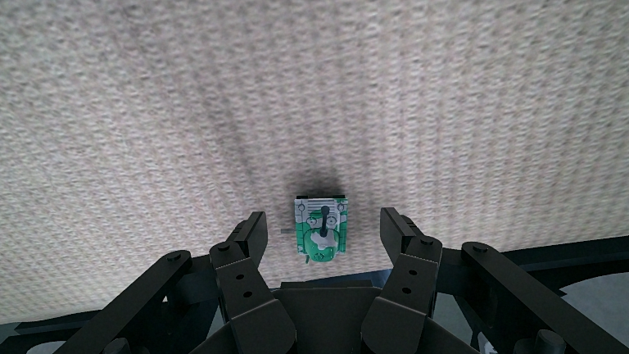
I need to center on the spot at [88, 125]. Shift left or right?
Left
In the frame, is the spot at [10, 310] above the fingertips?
No
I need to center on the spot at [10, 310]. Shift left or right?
Left
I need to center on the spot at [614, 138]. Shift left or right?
Right
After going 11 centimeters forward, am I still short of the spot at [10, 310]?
No
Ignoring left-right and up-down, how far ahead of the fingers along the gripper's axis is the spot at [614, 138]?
Approx. 0.8 inches
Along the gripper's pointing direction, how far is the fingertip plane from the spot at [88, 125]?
Approx. 0.5 inches
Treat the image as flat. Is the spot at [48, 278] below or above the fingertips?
Below
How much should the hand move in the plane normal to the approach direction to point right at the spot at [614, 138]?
Right: 7.2 inches, up: 2.0 inches
